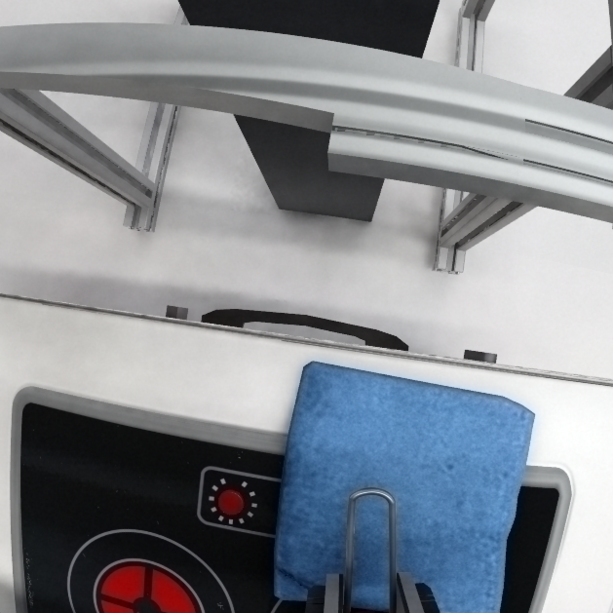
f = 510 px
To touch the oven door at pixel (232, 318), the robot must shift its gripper 9.6 centimeters left, 11.6 centimeters up and 21.7 centimeters forward.
